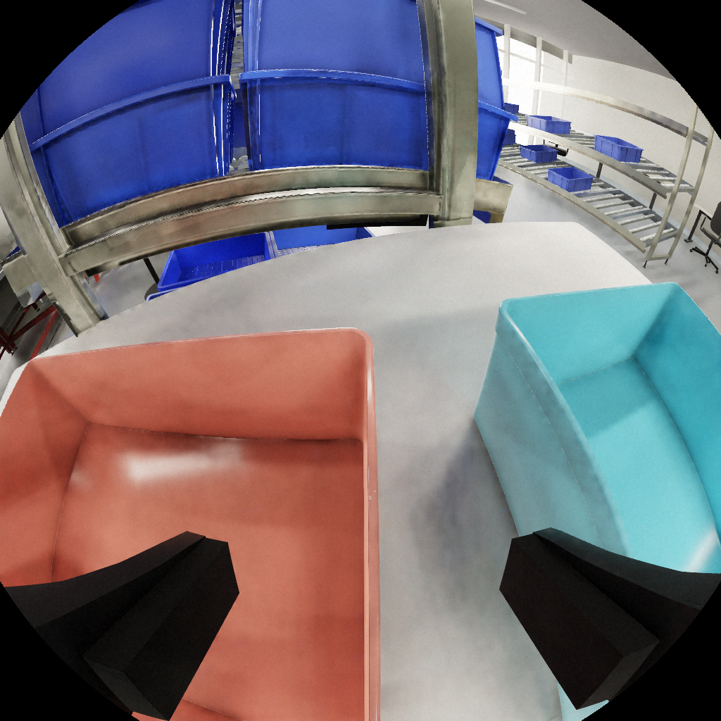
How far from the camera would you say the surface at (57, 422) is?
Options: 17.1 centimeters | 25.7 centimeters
17.1 centimeters
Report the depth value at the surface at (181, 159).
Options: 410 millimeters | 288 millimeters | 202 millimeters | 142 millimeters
288 millimeters
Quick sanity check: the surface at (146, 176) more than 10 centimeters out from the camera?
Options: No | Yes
Yes
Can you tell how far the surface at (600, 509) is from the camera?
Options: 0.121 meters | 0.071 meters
0.071 meters
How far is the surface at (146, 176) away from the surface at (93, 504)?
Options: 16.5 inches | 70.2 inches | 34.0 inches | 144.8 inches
16.5 inches
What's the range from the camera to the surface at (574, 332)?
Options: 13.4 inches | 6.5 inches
6.5 inches
